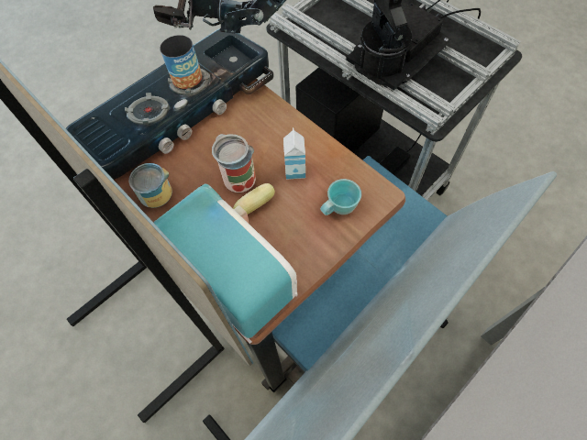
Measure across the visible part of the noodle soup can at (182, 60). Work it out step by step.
Real size ~ 6.1 cm
Opposite edges: (166, 66), (196, 56)
Apparent size = sqrt((196 - 166)**2 + (66 - 56)**2) = 32 px
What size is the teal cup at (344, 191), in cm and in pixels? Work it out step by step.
Real size ~ 6.5 cm
Opposite edges: (336, 212), (350, 179)
Apparent size = sqrt((350 - 336)**2 + (212 - 179)**2) = 36 px
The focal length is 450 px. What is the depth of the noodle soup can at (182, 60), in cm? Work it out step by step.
Distance = focal length * real size / apparent size = 450 * 6.1 / 32 = 85.8 cm
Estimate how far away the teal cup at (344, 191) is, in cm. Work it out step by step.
Distance = focal length * real size / apparent size = 450 * 6.5 / 36 = 81.2 cm
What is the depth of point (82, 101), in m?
1.863
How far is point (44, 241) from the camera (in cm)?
156.7
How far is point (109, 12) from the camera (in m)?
2.117
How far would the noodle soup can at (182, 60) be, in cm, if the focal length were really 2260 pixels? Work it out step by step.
Distance = focal length * real size / apparent size = 2260 * 6.1 / 32 = 430.8 cm
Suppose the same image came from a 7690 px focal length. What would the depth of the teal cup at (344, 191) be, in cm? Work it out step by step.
Distance = focal length * real size / apparent size = 7690 * 6.5 / 36 = 1388.5 cm
